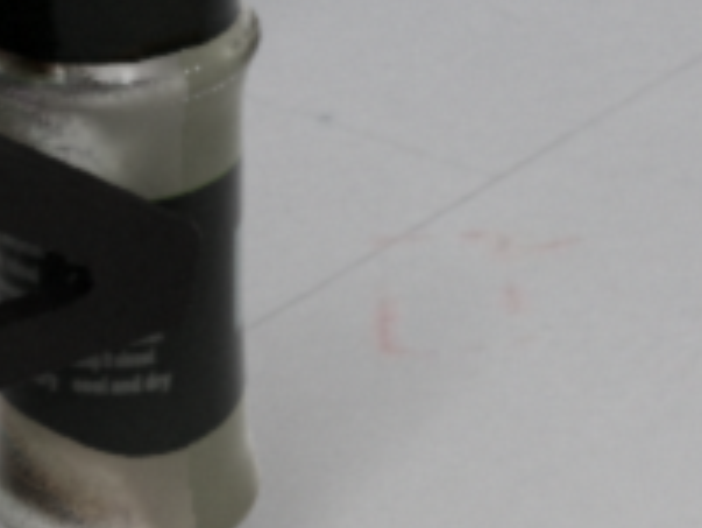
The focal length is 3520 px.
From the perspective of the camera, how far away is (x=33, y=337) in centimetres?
46.4

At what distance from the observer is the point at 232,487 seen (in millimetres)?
499

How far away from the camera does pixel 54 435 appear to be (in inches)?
19.19

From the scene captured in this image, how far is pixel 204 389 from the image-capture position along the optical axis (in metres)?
0.49

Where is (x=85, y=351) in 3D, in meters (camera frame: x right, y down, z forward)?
(-0.035, 0.012, 0.468)

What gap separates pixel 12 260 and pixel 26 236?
22mm

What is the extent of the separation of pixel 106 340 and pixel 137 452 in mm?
24

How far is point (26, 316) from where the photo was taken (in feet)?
1.52

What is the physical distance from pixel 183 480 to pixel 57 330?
3.8 centimetres

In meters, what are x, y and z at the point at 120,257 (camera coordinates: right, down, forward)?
(-0.030, -0.001, 0.464)

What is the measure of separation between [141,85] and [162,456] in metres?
0.06

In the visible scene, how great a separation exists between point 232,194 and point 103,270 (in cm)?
2.6

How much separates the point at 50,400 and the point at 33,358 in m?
0.02

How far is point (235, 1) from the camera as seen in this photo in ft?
1.54

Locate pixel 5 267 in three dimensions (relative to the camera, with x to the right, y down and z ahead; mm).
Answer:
(-47, 0, 480)

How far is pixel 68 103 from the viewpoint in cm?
45.9

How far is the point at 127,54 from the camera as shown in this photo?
45.8cm

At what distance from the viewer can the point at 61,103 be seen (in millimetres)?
459
